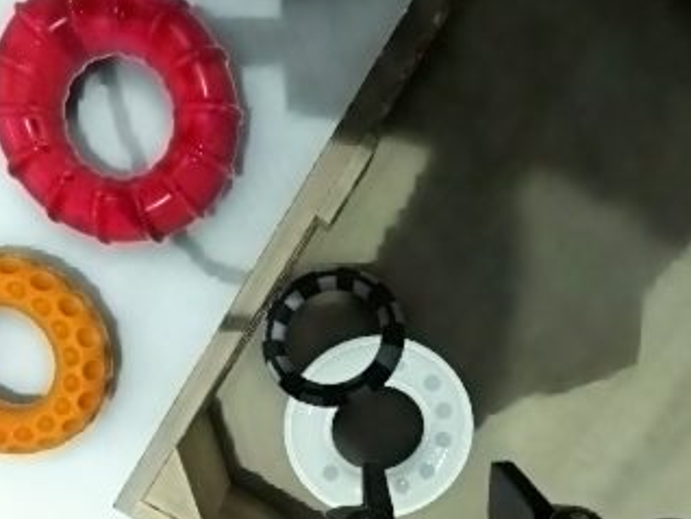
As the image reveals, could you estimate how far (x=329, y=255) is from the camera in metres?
0.23

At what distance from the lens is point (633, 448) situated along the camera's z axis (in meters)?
0.23

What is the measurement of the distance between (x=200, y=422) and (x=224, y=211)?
0.09 metres

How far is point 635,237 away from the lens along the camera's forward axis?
0.24 m

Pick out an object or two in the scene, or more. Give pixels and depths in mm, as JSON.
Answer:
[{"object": "white ring", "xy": [429, 461], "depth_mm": 211}, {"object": "red ring", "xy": [203, 137], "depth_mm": 207}]

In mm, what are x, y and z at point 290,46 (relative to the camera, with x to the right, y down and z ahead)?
(-23, -78, 237)

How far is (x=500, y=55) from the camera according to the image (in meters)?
0.24

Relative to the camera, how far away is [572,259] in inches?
9.29

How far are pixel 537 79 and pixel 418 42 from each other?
0.08 meters

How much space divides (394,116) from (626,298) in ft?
0.42

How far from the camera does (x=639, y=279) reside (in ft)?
0.78

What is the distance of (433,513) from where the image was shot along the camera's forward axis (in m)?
0.23

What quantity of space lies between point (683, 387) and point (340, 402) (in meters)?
0.16

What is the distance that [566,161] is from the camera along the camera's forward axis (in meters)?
0.24

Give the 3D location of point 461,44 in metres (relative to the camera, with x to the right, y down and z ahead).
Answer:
(0.045, -0.077, 0.236)
